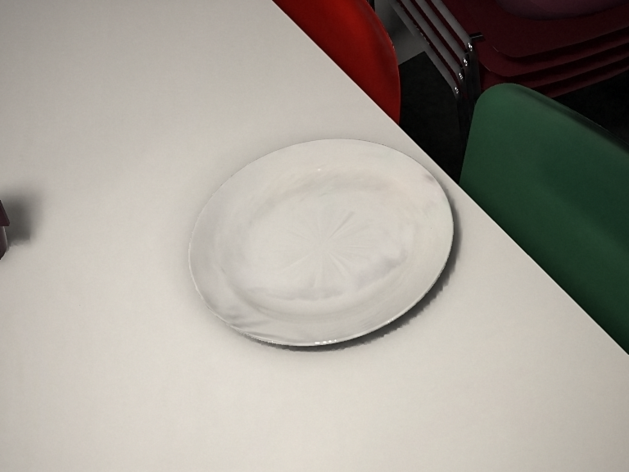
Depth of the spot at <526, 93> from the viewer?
1.28 metres.

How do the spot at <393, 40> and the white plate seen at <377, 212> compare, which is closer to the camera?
The white plate seen at <377, 212>.

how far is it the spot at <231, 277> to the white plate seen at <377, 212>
0.16 metres.

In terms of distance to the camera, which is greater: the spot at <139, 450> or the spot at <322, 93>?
The spot at <322, 93>.

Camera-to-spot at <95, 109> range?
1.42 metres.

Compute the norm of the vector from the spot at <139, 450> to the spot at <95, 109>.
0.47 metres.

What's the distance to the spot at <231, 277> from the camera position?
1.21 metres.

